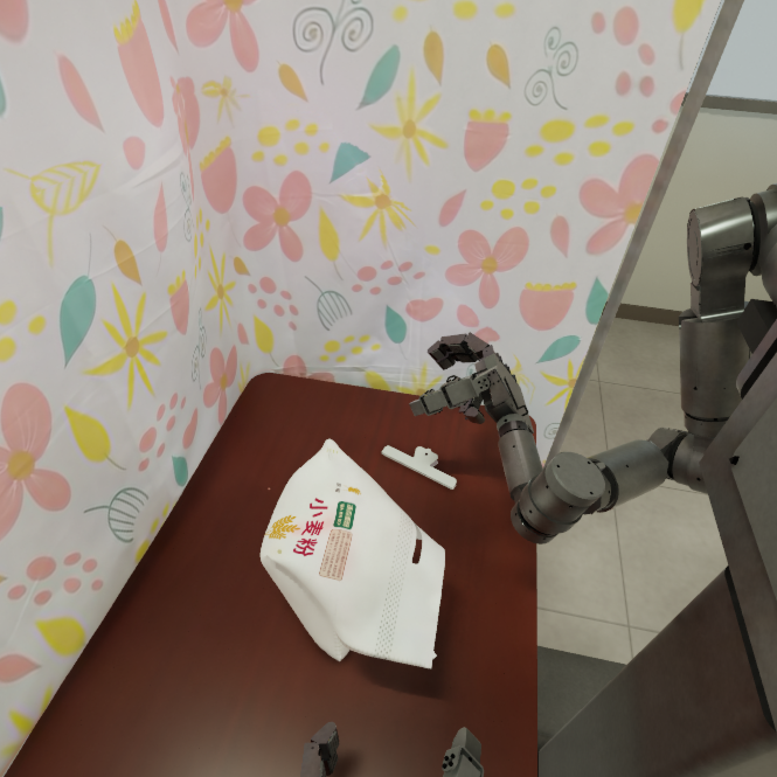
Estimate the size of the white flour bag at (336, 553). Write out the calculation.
Actual size ≈ 26.9 cm
Edges: (280, 497), (433, 648)
Apparent size = √((433 - 280)² + (648 - 497)²) = 215 px
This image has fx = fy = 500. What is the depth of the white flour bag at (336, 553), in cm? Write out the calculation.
Distance from the camera = focal length × actual size / apparent size = 500 × 26.9 / 215 = 62.6 cm
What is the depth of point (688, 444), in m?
0.677
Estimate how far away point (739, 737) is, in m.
0.369
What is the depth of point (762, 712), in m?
0.347
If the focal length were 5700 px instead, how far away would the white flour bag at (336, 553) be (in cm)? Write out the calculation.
Distance from the camera = focal length × actual size / apparent size = 5700 × 26.9 / 215 = 713.2 cm
